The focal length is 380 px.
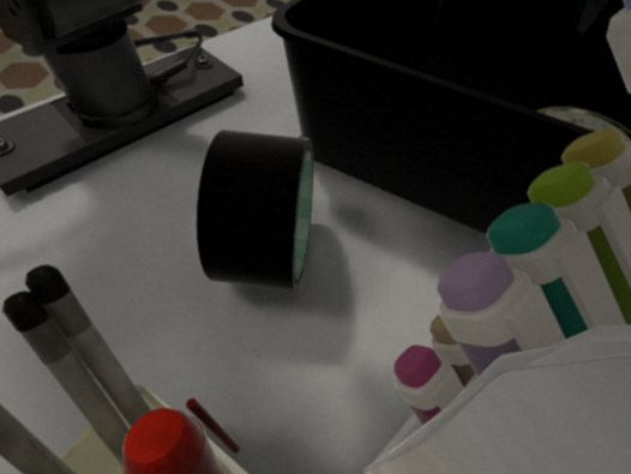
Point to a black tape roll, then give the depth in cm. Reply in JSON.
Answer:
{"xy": [236, 173], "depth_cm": 18.7}

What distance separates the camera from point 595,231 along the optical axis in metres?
0.074

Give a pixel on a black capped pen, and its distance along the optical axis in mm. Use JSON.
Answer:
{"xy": [34, 316], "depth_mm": 103}

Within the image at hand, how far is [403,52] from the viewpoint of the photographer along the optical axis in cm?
38.1

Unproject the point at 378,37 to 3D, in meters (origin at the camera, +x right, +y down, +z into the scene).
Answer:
(0.060, -0.185, 0.357)

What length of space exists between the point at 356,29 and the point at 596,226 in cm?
29.7

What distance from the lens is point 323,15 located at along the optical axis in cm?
27.0

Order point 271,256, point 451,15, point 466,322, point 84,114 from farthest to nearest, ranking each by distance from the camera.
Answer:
point 451,15 > point 84,114 > point 271,256 > point 466,322

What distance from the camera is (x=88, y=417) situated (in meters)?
0.120

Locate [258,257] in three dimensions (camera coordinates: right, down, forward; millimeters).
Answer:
(-28, 10, 189)

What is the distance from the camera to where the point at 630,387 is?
1.45 inches

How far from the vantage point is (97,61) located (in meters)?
0.272

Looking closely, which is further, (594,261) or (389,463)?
(389,463)

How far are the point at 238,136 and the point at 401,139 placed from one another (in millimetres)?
99

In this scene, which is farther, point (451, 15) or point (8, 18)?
point (451, 15)

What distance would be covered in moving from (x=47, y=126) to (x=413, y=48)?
33.6 centimetres

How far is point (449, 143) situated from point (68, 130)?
0.285 m

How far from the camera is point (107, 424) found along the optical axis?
12.3 cm

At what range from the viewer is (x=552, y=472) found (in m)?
0.056
